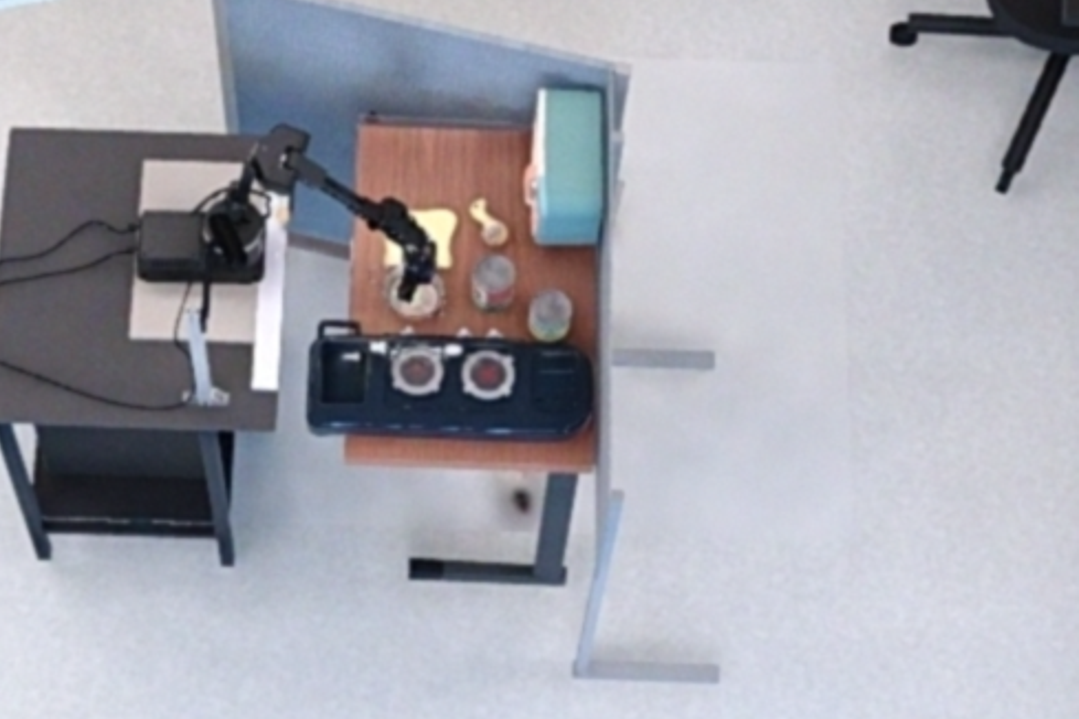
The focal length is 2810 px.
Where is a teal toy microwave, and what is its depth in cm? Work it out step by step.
Location: (572, 197)
Edge pixels: (563, 90), (563, 244)
Size in pixels = 244 - 90 = 154 px
True size ≈ 24.9 cm
Depth = focal length * true size / size in pixels = 2810 * 24.9 / 154 = 454.3 cm
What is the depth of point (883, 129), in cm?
549.8
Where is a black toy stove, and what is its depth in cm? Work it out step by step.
Location: (413, 378)
Edge pixels: (307, 377), (593, 387)
Size in pixels = sqrt((593 - 307)^2 + (387 - 377)^2) = 286 px
True size ≈ 45.3 cm
Depth = focal length * true size / size in pixels = 2810 * 45.3 / 286 = 445.1 cm
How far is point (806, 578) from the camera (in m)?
5.109
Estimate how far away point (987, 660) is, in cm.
504.3
